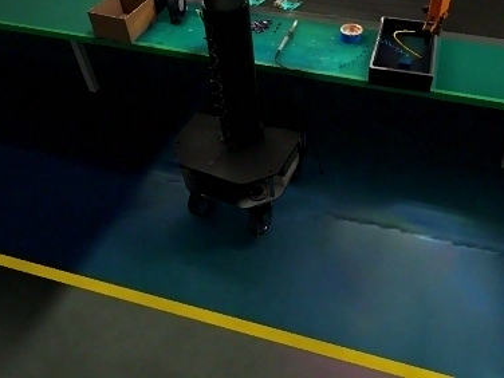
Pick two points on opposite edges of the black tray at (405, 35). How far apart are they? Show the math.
Real size ≈ 23.0 cm
Opposite edges: (373, 49), (435, 58)
Size in the image = √((435 - 373)² + (58 - 49)²) = 63 px
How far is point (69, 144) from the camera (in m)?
2.485
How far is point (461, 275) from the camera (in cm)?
191.0
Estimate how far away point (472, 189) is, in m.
2.230
